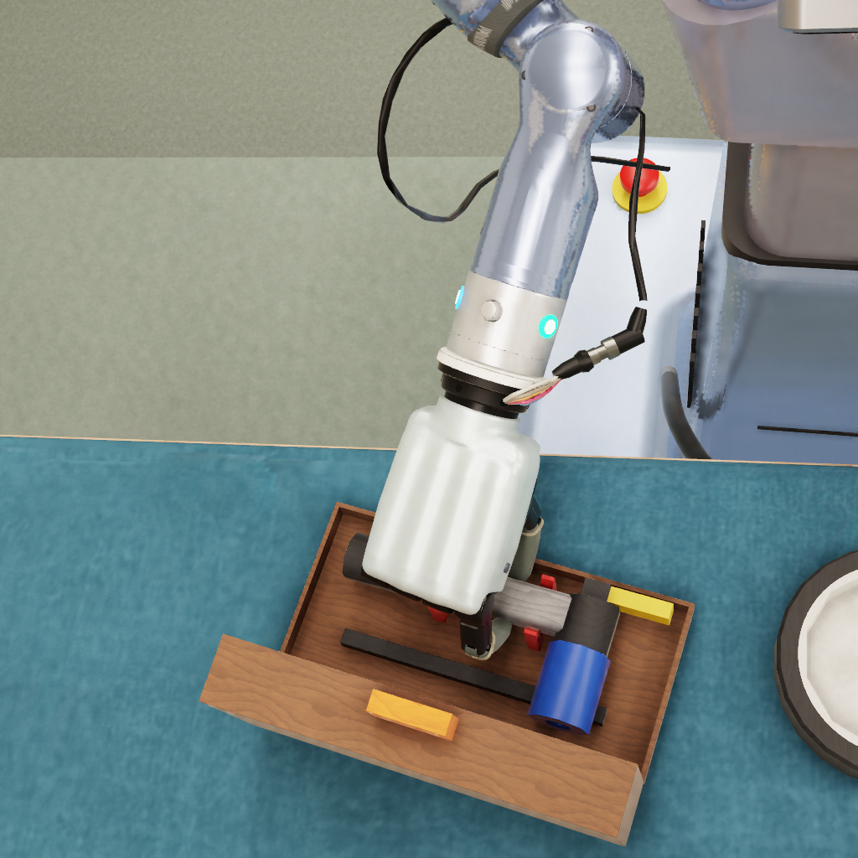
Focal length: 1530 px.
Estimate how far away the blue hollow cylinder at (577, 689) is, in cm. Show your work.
Physical span ≈ 3.8 cm
Endpoints: (538, 677), (599, 696)
Apparent span = √((599 - 538)² + (696 - 677)²) = 64 px
Distance = focal length · physical span / apparent span = 1530 · 3.8 / 64 = 90.8 cm
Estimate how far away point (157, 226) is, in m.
2.061
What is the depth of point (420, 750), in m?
0.807
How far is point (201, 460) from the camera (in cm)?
103.0
